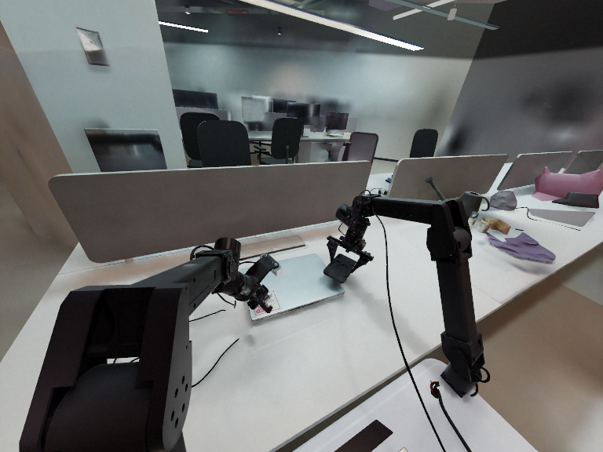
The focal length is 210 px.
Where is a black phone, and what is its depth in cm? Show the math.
Location: (340, 269)
Edges: (330, 262), (350, 273)
Apparent size = sqrt((350 - 330)^2 + (273 - 262)^2) = 23 px
Real size ≈ 8.1 cm
Depth = focal length * real size / apparent size = 210 * 8.1 / 23 = 74.0 cm
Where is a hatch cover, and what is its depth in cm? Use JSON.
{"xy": [282, 245], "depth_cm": 97.1}
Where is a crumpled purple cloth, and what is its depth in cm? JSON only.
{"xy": [523, 249], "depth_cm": 108.0}
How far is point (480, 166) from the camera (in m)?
1.552
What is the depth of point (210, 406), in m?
0.453
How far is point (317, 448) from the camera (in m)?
0.416
